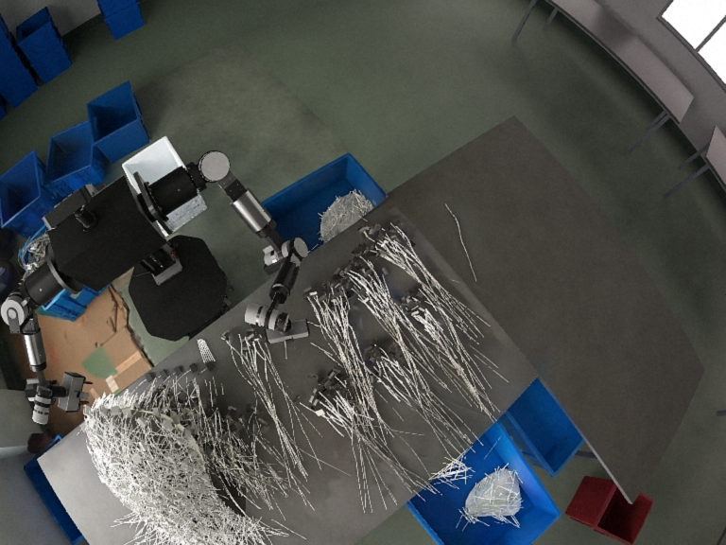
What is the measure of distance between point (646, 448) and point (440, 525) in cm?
113.4

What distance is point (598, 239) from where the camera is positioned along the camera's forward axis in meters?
1.70

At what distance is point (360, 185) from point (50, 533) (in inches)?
103.22

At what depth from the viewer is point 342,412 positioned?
1.29 m

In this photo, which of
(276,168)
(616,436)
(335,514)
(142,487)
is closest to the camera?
(142,487)

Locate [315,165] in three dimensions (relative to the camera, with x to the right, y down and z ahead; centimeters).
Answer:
(-33.3, -74.8, 249.2)

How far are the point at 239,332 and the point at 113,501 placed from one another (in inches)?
36.04

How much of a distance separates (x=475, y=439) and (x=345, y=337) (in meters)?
0.66

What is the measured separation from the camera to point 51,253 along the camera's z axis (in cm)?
90.0

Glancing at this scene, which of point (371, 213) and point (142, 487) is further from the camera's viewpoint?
point (371, 213)

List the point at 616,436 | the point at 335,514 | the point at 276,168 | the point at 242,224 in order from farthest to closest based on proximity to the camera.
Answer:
the point at 276,168, the point at 242,224, the point at 616,436, the point at 335,514

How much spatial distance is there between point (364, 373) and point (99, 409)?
3.036 ft

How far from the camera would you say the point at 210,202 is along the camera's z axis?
230.8 centimetres

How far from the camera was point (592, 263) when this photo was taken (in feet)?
5.38

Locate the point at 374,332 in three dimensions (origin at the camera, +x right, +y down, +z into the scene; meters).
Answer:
(0.045, 0.230, 1.402)

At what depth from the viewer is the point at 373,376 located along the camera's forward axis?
1.35m

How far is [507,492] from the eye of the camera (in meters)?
1.43

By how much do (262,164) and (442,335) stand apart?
1.75 metres

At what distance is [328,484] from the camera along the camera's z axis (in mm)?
1199

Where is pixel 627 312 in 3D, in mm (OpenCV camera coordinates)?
(1380, 210, 1584)

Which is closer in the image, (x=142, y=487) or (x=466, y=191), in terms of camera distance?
(x=142, y=487)

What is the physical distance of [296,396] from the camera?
1.27m

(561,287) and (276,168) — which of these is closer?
(561,287)
